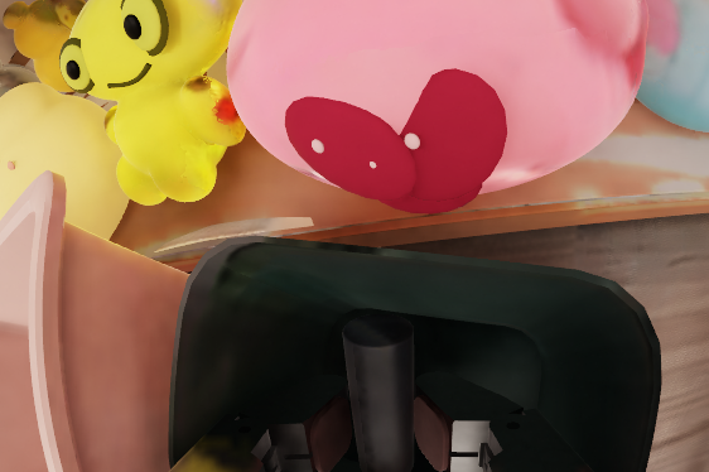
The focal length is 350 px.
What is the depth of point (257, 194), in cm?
20.3
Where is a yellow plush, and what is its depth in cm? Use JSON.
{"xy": [153, 20], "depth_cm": 10.8}
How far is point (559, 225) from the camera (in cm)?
19.2
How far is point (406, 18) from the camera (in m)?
0.07
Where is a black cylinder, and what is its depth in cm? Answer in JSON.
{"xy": [382, 375], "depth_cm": 13.3}
